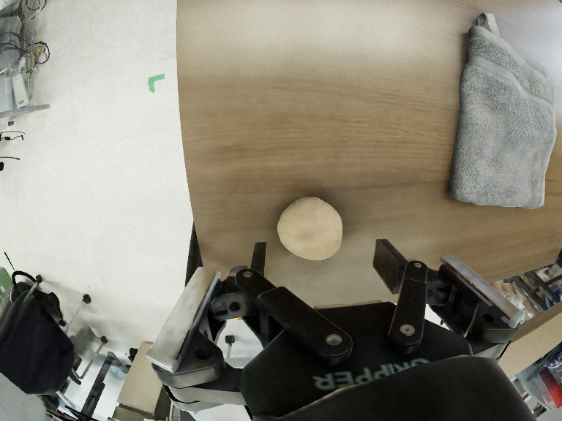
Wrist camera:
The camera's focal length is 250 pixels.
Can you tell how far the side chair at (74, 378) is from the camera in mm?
Somewhere near 948 mm.

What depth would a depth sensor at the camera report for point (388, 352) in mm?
It's roughly 67 mm from the lens.

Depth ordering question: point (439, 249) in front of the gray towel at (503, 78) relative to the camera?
no

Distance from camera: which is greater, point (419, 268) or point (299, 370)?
Point (419, 268) is the more distant one.

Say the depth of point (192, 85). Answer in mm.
Point (192, 85) sits about 169 mm away.

